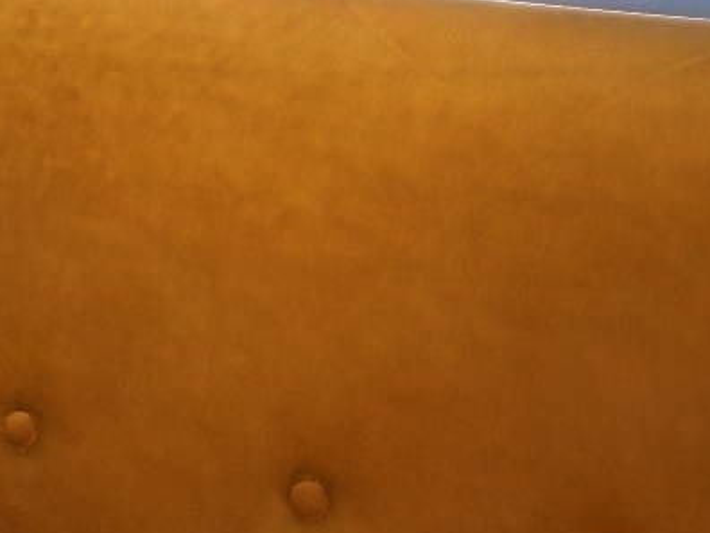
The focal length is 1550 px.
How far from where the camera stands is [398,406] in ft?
2.691

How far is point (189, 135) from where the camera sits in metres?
0.858

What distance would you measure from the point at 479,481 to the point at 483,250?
120mm

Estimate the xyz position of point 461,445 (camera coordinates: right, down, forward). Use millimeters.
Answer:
(55, 93, 811)

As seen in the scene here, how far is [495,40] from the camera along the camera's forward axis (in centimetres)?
82.3

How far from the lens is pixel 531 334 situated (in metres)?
0.797

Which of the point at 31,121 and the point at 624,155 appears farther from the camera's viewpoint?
the point at 31,121

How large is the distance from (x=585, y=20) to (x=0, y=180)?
1.134ft

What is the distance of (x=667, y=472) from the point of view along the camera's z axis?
0.782 meters

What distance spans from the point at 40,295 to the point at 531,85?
30.5 cm

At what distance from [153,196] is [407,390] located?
0.181 meters

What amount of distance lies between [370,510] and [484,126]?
0.213 meters

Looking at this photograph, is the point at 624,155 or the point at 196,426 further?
the point at 196,426

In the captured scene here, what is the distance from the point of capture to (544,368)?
0.796m

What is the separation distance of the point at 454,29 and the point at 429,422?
0.210 metres

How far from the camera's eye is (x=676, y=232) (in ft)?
2.551

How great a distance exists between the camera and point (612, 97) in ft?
2.607

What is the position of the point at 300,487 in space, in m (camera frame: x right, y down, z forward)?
(-0.030, 0.120, 0.841)

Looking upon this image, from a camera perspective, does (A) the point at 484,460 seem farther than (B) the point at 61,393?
No

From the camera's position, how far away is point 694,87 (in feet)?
2.583

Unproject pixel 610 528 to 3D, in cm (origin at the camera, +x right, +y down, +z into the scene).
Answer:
(12.9, 13.2, 79.3)
